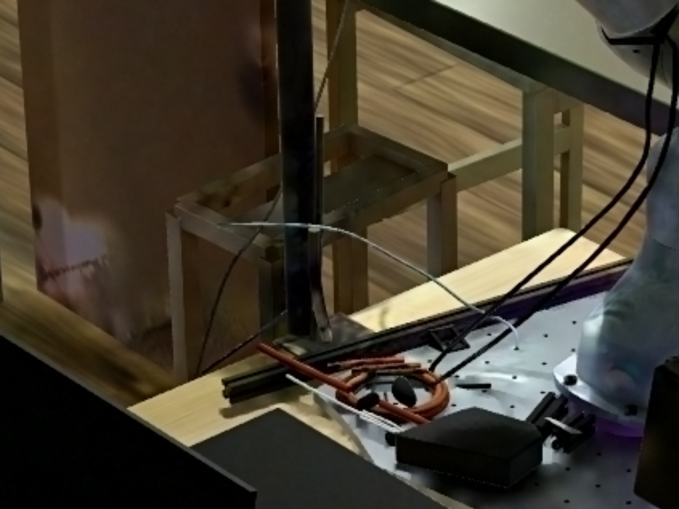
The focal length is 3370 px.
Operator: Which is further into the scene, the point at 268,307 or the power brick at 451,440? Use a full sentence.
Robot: Between the point at 268,307 and the power brick at 451,440, the one lying at greater depth is the point at 268,307.
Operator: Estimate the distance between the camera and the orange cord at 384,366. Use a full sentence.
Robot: The camera is separated from the orange cord at 384,366 by 3.28 m.
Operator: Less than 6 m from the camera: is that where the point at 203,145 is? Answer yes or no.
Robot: Yes
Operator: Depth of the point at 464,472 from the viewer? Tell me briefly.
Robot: The point at 464,472 sits 3.12 m from the camera.
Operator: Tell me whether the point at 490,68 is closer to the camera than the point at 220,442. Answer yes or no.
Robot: No
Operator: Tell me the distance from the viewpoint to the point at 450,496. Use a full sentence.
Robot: Measured from the camera, the point at 450,496 is 3.10 m away.
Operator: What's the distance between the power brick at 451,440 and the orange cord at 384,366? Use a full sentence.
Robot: Taking depth into account, the power brick at 451,440 and the orange cord at 384,366 are 0.18 m apart.
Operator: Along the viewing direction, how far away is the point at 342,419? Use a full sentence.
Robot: Along the camera's viewing axis, the point at 342,419 is 3.23 m out.
